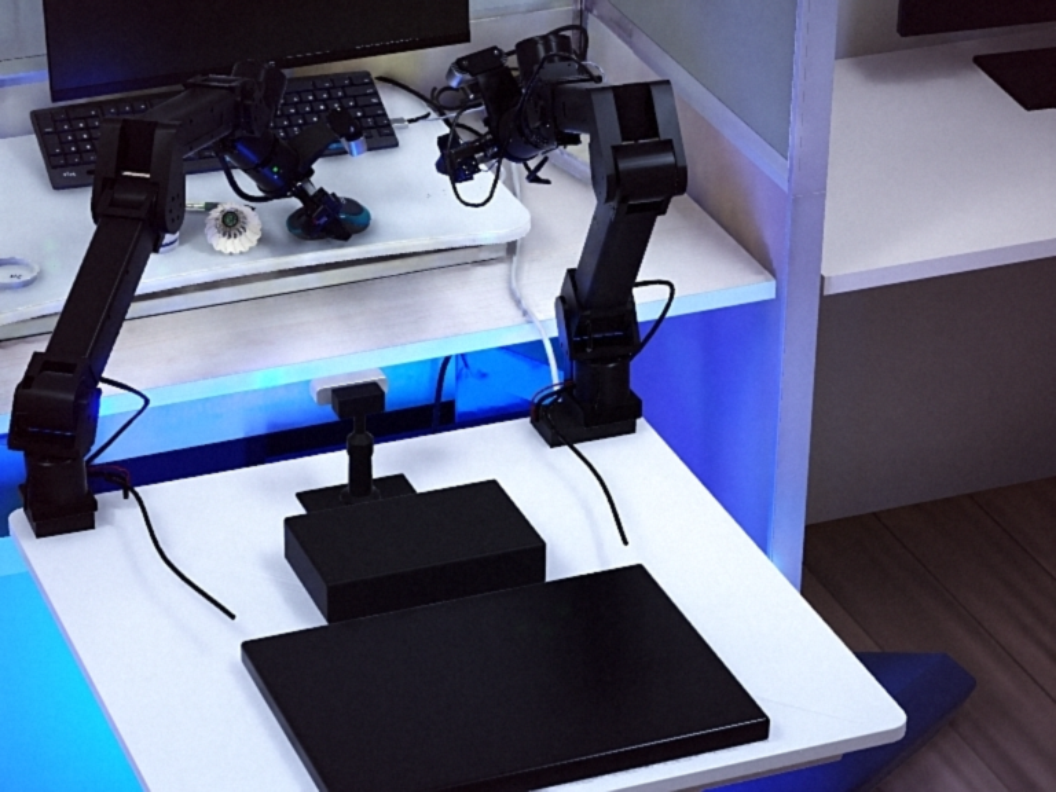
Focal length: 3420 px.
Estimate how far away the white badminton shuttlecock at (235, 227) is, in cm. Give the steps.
Physical size ≈ 6.3 cm
Endpoints: (206, 227), (260, 227)
Size in the image = 260 - 206 = 54 px
Depth = focal length * physical size / size in the image = 3420 * 6.3 / 54 = 399.0 cm
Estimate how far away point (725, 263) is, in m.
4.068
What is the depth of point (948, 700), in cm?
448.0
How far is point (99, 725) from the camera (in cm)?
393.0
